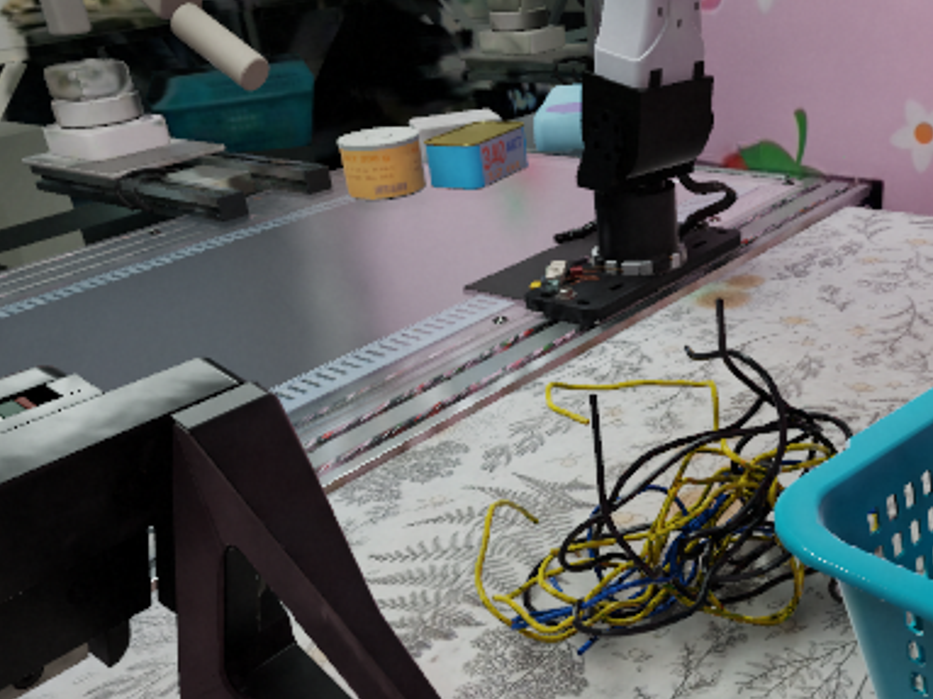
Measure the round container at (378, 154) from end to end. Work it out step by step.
Physical size ≈ 7.7 cm
Edge pixels: (343, 169), (420, 158)
Size in the image = √((420 - 343)² + (169 - 158)²) = 78 px
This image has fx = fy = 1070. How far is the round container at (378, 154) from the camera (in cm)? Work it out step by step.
Distance from the camera = focal length × physical size / size in the image = 1070 × 7.7 / 78 = 105.6 cm
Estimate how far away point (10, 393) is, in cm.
17.3
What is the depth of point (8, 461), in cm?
15.7
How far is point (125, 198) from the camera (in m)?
1.147
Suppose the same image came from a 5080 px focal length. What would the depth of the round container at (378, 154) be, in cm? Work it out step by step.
Distance from the camera = focal length × physical size / size in the image = 5080 × 7.7 / 78 = 501.5 cm
